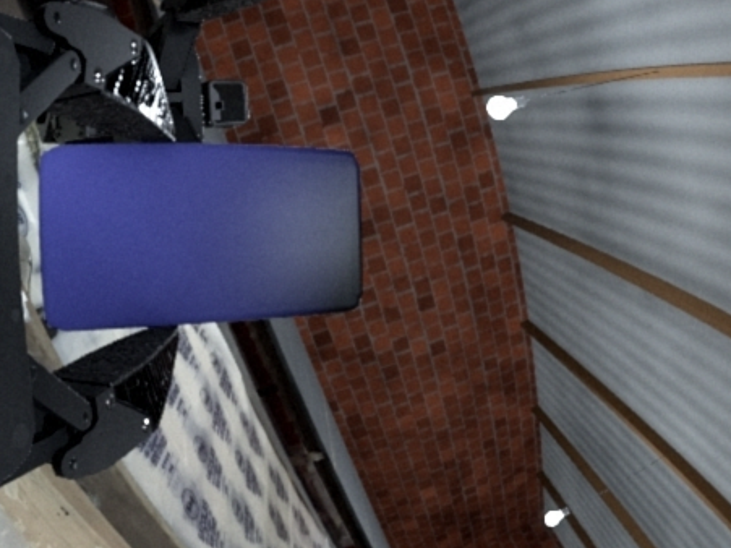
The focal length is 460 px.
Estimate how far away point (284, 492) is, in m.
1.647
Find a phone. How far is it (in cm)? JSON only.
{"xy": [143, 203], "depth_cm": 17.2}
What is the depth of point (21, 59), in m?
0.086
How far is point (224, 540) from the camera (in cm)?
94.8
